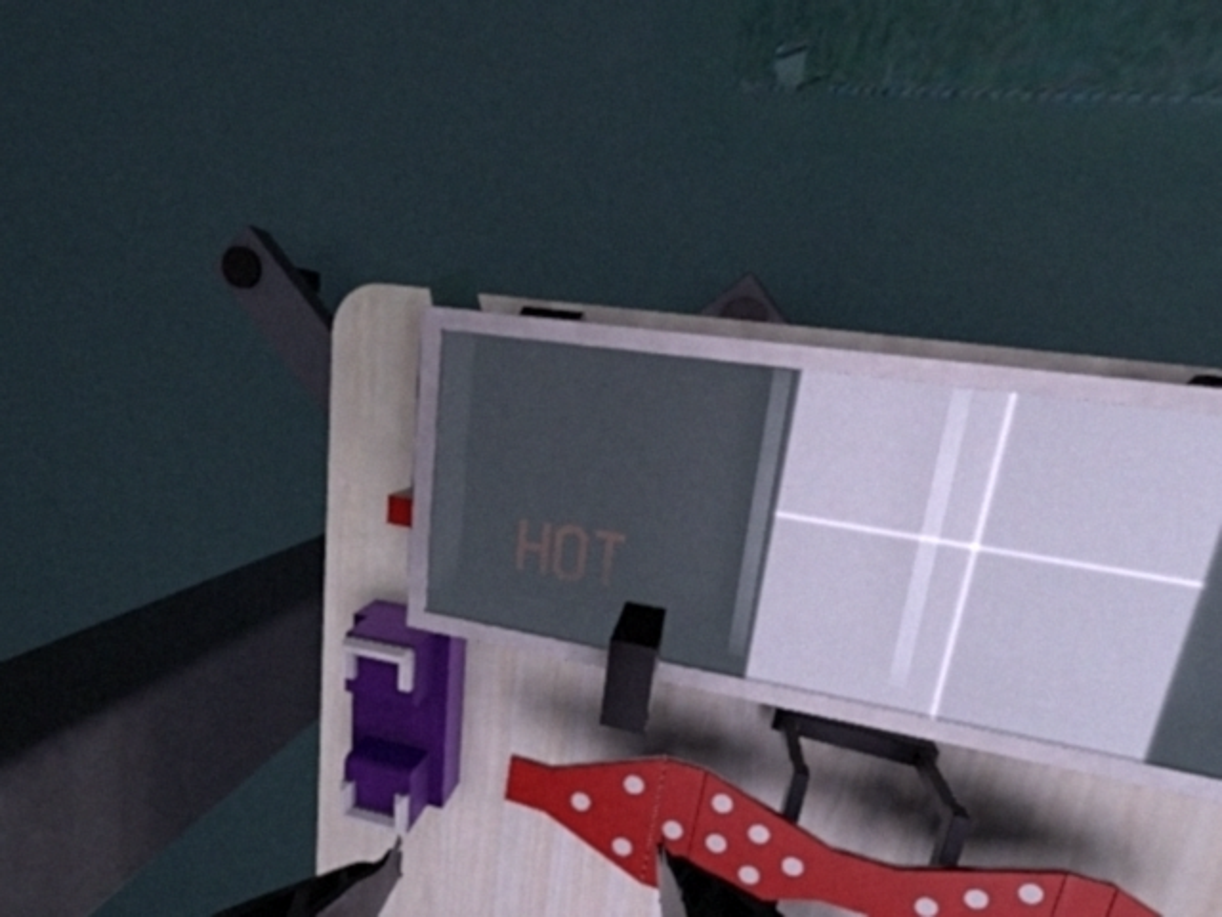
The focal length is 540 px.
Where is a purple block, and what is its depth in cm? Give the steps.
Location: (428, 671)
Edge pixels: (351, 714), (461, 720)
Span in pixels = √((461 − 351)² + (720 − 714)²) = 110 px
Actual span ≈ 5.3 cm
Depth = focal length × actual span / span in pixels = 540 × 5.3 / 110 = 26.0 cm
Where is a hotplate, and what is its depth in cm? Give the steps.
Location: (1016, 587)
Edge pixels: (798, 710), (835, 347)
Span in pixels = √((835 − 798)² + (710 − 347)²) = 365 px
Actual span ≈ 11.6 cm
Depth = focal length × actual span / span in pixels = 540 × 11.6 / 365 = 17.2 cm
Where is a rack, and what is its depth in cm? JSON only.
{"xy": [881, 746], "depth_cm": 22.5}
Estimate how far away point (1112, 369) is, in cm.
19.7
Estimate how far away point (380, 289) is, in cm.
24.7
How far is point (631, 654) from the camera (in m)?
0.156
